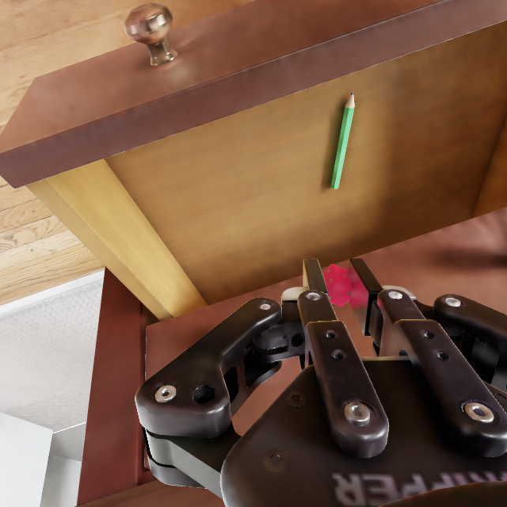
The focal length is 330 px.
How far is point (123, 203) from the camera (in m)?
0.25
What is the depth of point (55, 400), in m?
1.43
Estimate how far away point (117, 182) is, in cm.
25.4
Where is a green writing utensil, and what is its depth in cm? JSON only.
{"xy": [350, 101], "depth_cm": 24.8}
